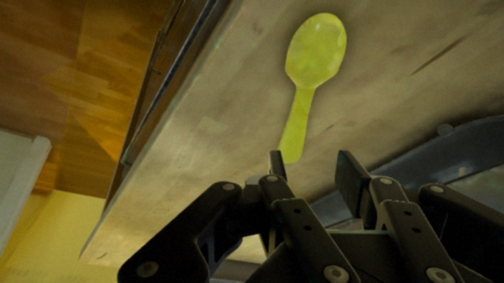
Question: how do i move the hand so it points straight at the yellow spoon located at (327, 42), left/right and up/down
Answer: 8 mm to the right; 68 mm up.

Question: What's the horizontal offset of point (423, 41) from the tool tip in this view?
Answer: 67 mm to the right.

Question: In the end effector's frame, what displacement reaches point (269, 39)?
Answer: 22 mm to the left; 69 mm up; 25 mm forward.

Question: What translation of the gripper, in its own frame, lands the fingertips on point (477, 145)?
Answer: 152 mm to the right; 14 mm down; 67 mm forward.

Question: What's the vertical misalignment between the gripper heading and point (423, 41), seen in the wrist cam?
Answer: 68 mm up.

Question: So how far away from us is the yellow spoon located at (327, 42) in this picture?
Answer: Around 156 mm.

